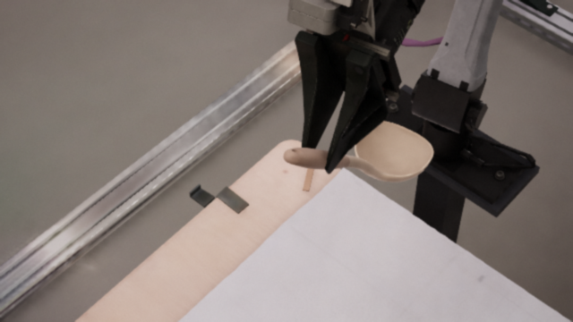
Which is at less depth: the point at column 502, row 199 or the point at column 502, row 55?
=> the point at column 502, row 199
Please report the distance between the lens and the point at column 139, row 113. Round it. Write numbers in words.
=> two hundred thirty-two centimetres
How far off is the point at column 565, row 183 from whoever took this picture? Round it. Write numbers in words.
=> two hundred nineteen centimetres
